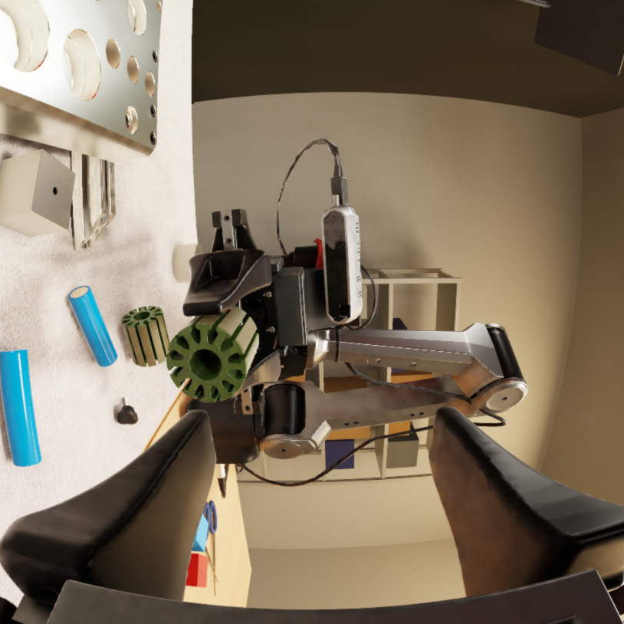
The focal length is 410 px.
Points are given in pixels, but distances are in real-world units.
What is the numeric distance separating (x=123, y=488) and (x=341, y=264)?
23.3 cm

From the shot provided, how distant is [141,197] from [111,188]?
12.0 cm

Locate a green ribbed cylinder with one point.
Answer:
(222,354)

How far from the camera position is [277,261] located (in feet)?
0.96

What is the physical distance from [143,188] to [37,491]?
31.3 centimetres

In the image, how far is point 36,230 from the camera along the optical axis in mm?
201

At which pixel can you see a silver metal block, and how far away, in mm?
[50,186], 189 mm

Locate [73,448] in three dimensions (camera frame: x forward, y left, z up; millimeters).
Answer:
(247, 172, -96)

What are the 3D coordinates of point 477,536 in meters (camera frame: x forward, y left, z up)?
(0.080, -0.039, -0.052)

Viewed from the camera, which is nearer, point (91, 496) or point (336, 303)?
point (91, 496)

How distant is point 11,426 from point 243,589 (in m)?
0.81

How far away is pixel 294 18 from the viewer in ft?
4.51

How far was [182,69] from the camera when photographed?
19.41 inches

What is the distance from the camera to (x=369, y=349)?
0.41m

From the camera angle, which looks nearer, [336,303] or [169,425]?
[336,303]

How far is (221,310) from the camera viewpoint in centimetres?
19.8

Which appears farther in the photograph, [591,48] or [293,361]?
[591,48]

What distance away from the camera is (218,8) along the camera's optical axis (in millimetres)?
1222

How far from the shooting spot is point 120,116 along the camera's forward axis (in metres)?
0.21
